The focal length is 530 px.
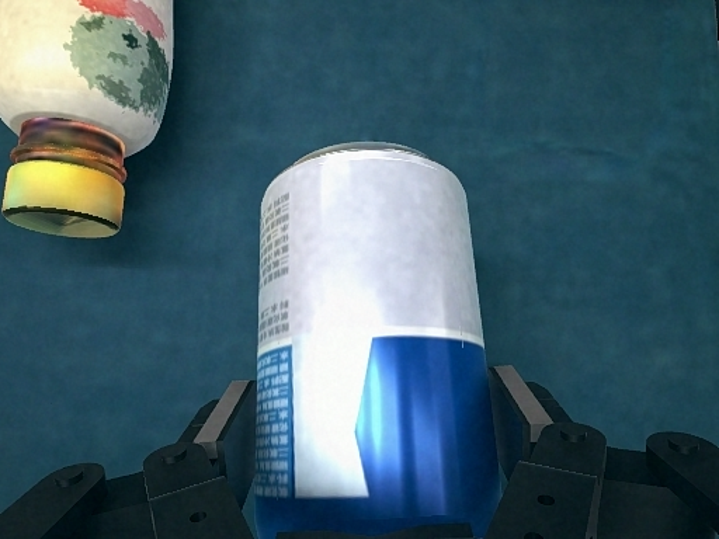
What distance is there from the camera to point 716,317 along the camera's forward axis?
0.21m

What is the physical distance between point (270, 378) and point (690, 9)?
25.4 centimetres

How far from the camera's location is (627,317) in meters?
0.22

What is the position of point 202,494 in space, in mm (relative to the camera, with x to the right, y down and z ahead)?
(-25, 36, 85)

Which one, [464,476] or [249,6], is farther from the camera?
[249,6]

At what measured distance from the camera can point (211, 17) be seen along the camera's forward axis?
252mm

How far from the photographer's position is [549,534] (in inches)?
2.78

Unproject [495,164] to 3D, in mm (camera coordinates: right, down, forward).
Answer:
(59, -46, 231)

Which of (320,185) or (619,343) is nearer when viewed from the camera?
(320,185)

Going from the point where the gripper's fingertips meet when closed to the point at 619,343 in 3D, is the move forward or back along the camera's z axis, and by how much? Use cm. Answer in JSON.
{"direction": "forward", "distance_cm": 6.3}

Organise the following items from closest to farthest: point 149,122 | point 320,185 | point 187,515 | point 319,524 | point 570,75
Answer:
1. point 187,515
2. point 319,524
3. point 320,185
4. point 149,122
5. point 570,75

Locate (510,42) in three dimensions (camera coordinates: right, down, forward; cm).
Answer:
(6.9, -10.4, 24.3)

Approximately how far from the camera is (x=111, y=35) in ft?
0.62

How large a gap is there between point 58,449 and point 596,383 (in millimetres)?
219

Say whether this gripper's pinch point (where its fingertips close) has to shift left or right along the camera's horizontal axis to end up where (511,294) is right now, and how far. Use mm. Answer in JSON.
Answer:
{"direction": "right", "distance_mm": 60}

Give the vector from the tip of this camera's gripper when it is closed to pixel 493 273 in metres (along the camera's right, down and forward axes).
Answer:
(0.052, -0.038, 0.071)

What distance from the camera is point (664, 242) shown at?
22.2 cm

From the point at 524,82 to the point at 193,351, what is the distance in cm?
18.8

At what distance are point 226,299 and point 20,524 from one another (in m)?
0.14

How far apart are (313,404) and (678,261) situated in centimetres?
17.8

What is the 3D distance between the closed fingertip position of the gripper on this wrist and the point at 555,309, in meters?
0.10

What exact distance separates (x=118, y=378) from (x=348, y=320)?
140 millimetres

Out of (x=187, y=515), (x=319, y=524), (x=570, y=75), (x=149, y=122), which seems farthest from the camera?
(x=570, y=75)

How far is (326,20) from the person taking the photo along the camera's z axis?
0.817 feet

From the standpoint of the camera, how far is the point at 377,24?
0.25 meters

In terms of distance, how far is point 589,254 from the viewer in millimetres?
222

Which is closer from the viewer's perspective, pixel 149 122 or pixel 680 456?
pixel 680 456
